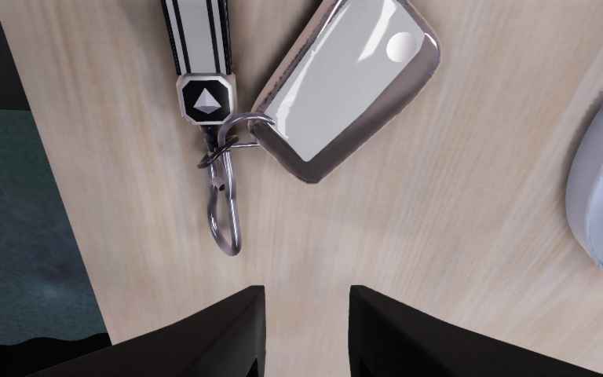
Where along the depth axis is pixel [274, 138], counting from the camera? Roughly is fine.
Answer: 0.14 m
I'm wondering how far pixel [235, 111] is from the key fob keychain at [318, 120]. Roughly is fine.
Answer: 0.03 m
Find the distance between pixel [235, 111] and the camera. Roughly is fine.
Answer: 0.13 m
